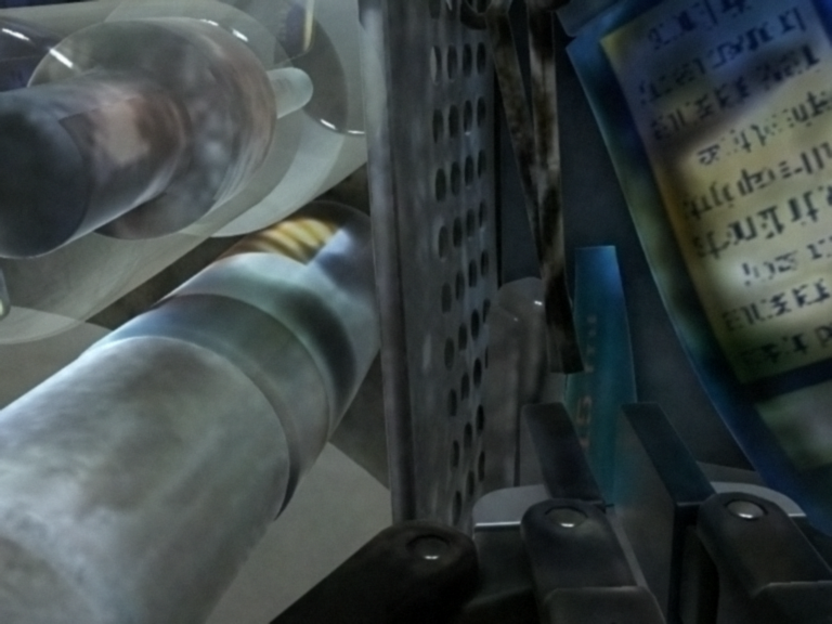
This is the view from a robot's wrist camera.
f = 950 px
Input: If the gripper were to line up with the surface at 496,173, would it shift left or right?
Output: Left.
Input: If the gripper were to line up with the surface at 470,70, would it shift left or right?
Output: Left.
Input: How far across, left or right, is the surface at 610,456 from the jaws?
Output: Right: 0.6 centimetres.
Input: Distance the end effector must still advance to come level with the surface at 496,173?
Output: 3.5 centimetres.
